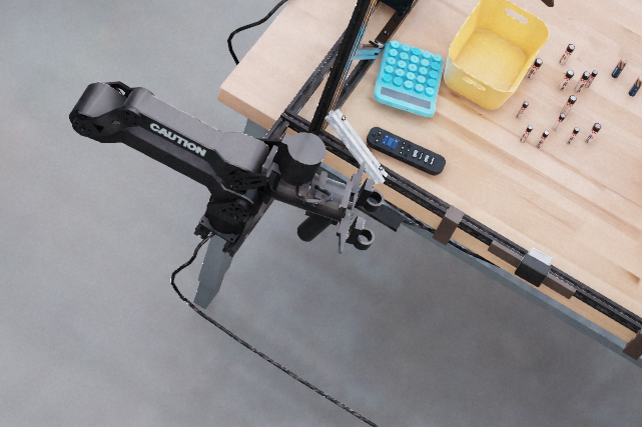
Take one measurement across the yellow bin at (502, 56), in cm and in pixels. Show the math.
Actual size ~ 14.8 cm
Edge pixels: (458, 31), (526, 72)
Apparent size = sqrt((526 - 458)**2 + (72 - 31)**2) = 79 px
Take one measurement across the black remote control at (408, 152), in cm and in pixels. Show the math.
Actual size ~ 14.3 cm
Edge pixels: (367, 134), (443, 168)
Apparent size = sqrt((443 - 367)**2 + (168 - 134)**2) = 83 px
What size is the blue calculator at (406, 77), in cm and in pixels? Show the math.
Actual size ~ 11.1 cm
Edge pixels: (378, 71), (438, 85)
Apparent size = sqrt((438 - 378)**2 + (85 - 71)**2) = 62 px
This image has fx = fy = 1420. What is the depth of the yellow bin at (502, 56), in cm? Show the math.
Distance = focal length * actual size / apparent size = 1420 * 14.8 / 79 = 266.0 cm
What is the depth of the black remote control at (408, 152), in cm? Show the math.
Distance = focal length * actual size / apparent size = 1420 * 14.3 / 83 = 244.7 cm
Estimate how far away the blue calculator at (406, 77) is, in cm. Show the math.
Distance = focal length * actual size / apparent size = 1420 * 11.1 / 62 = 254.2 cm
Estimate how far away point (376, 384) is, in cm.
313.8
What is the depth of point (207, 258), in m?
2.973
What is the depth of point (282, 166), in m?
2.064
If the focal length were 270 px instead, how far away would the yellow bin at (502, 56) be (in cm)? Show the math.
Distance = focal length * actual size / apparent size = 270 * 14.8 / 79 = 50.6 cm
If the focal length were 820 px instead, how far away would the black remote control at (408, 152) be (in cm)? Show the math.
Distance = focal length * actual size / apparent size = 820 * 14.3 / 83 = 141.3 cm
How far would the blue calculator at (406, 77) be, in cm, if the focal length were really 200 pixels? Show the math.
Distance = focal length * actual size / apparent size = 200 * 11.1 / 62 = 35.8 cm
